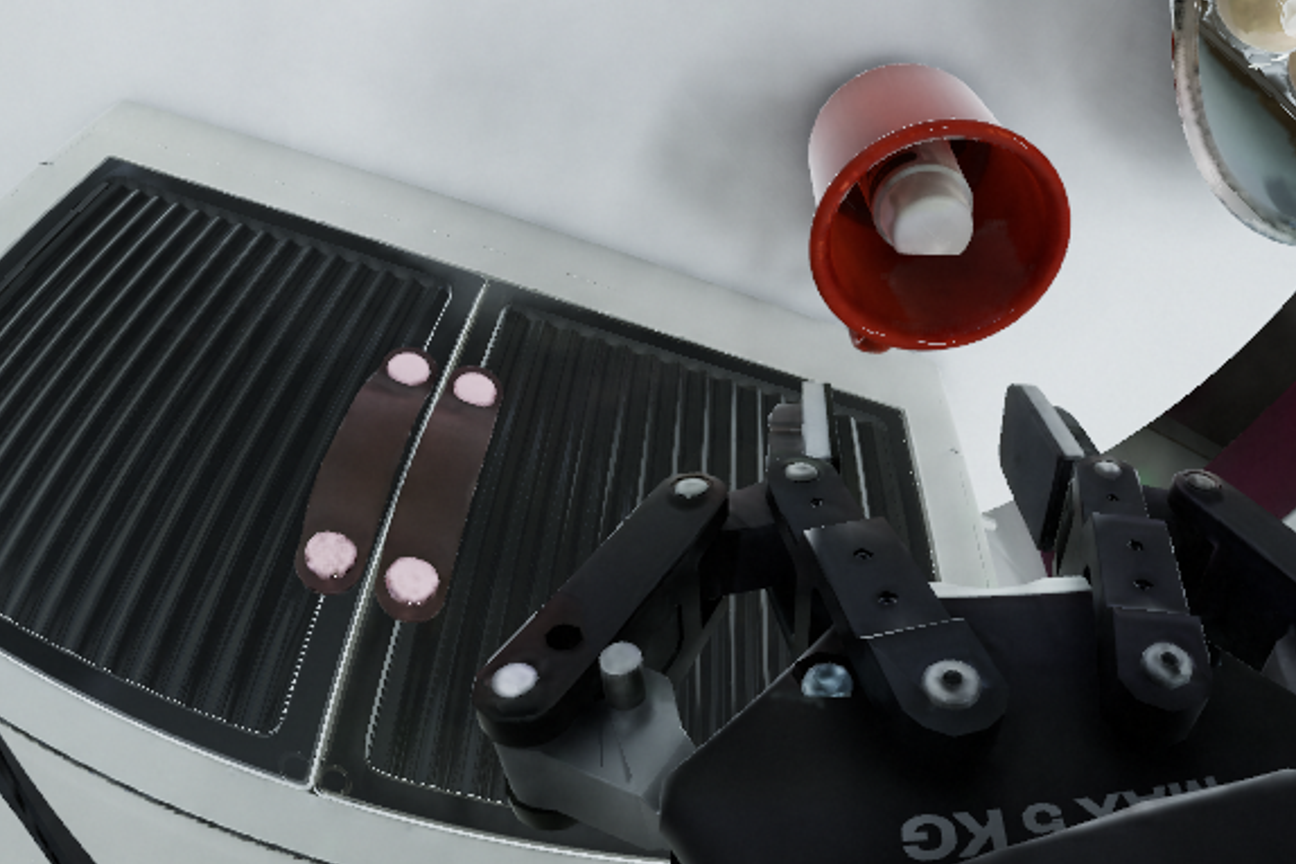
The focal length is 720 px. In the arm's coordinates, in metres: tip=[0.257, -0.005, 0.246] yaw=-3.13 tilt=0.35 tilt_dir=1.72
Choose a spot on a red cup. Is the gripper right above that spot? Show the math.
Red cup: at (1039, 213)
Where the gripper would land: (834, 137)
Offset right in the image ≈ 0.066 m
Offset up in the image ≈ 0.002 m
Image right, in the arm's axes = (cos(yaw), sin(yaw)) = (cos(-3.13), sin(-3.13)) = (-1.000, -0.012)
Image up, in the arm's axes = (-sin(yaw), cos(yaw)) = (0.012, -1.000)
Move = offset right × image right + offset up × image up = 0.066 × (-1.000, -0.012) + 0.002 × (0.012, -1.000) = (-0.066, -0.003) m
New position = tip + move = (0.257, -0.005) + (-0.066, -0.003) = (0.191, -0.008) m
Length of the move = √((-0.066)² + (-0.003)²) = 0.066 m
Lined up (within 0.02 m)? 0.066 ≥ 0.02, so no
